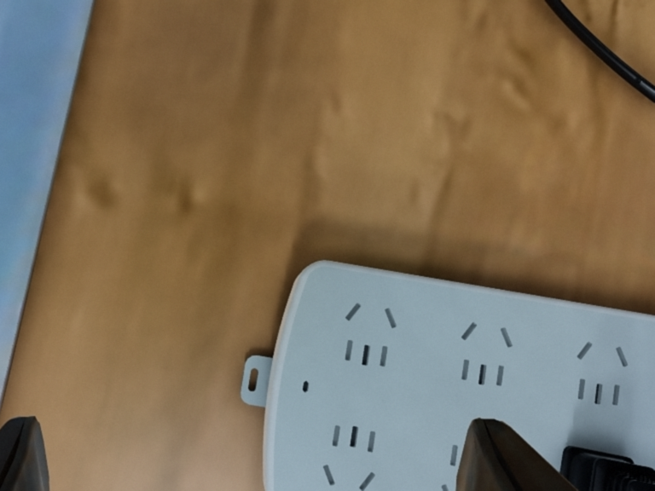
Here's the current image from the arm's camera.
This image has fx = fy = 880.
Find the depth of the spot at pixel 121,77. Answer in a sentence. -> The camera is 36 cm from the spot at pixel 121,77.
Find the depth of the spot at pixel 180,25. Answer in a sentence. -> The camera is 36 cm from the spot at pixel 180,25.
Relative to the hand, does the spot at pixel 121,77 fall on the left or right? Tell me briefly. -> My answer: left.
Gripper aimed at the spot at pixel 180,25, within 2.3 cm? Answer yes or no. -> No
